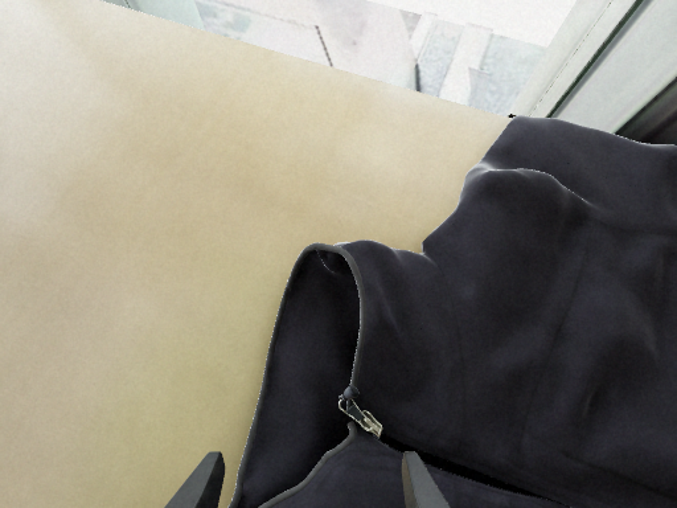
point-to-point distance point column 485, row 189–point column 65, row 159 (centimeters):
35
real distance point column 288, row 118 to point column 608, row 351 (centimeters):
30
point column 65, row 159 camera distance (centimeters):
29
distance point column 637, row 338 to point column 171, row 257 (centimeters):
32
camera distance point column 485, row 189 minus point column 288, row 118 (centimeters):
-10
